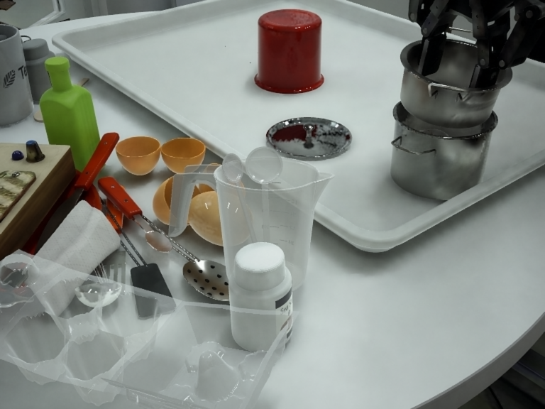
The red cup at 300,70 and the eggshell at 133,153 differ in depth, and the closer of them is the eggshell.
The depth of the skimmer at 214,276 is 541 millimetres.
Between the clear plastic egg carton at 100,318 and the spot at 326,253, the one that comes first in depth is the clear plastic egg carton at 100,318.
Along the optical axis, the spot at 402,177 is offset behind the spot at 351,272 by 89 millimetres.
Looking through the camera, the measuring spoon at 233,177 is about 520 millimetres away.
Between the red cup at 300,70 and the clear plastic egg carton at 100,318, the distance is 468 millimetres.
